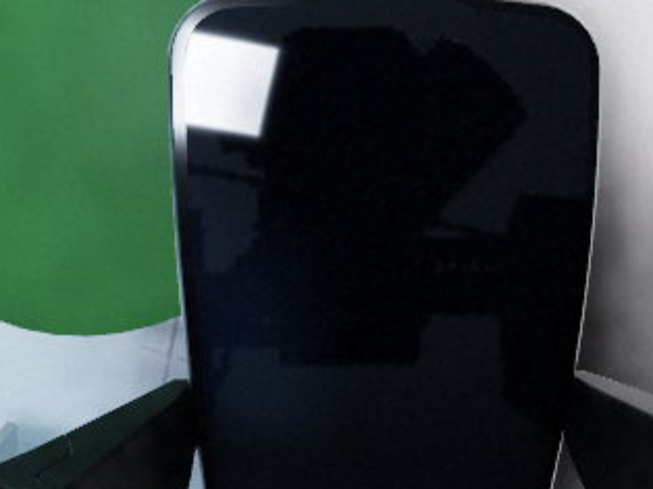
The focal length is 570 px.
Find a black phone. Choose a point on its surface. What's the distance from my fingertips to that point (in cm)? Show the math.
Where the fingertips would meet: at (373, 404), depth ≈ 11.1 cm
Black phone: at (346, 373), depth ≈ 10.0 cm
Forward = object depth − fingertip depth = 10.0 − 11.1 = -1.1 cm
Right of the fingertips ≈ -0.6 cm
Down from the fingertips ≈ -0.8 cm
Straight-line distance = √(forward² + right² + down²) = √((-1.1)² + (-0.6)² + (-0.8)²) = 1.5 cm
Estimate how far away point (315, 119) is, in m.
0.087
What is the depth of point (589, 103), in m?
0.086
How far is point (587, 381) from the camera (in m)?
0.098
